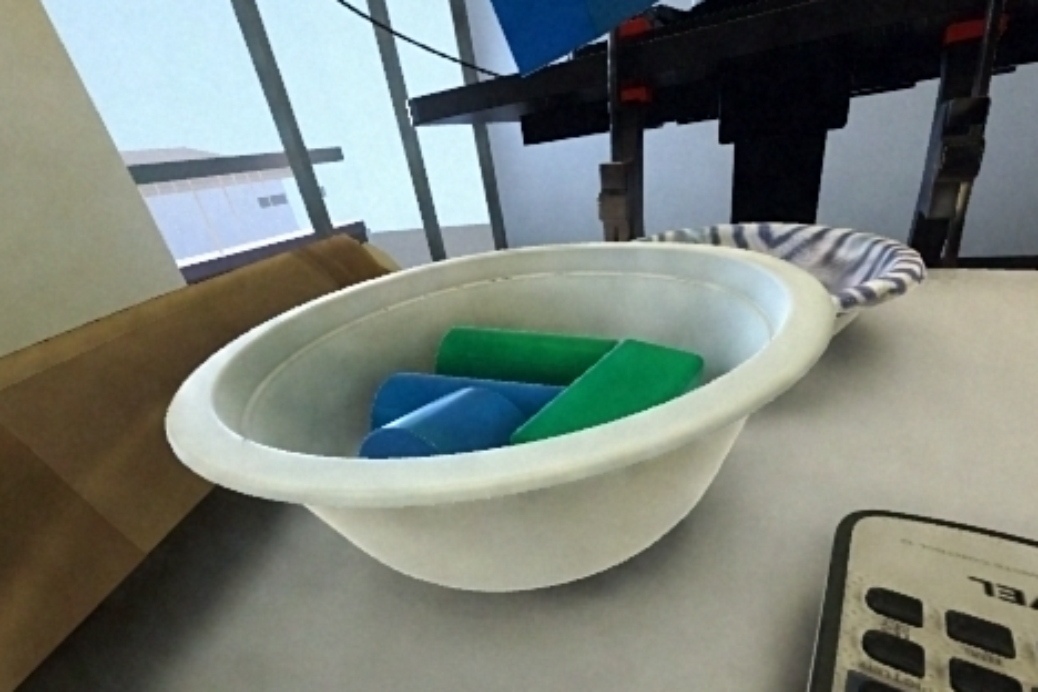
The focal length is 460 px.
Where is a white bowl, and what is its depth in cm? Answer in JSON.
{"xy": [755, 307], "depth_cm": 12.4}
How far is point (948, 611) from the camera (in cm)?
7.3
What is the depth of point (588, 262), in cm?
18.3
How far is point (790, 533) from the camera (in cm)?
12.0
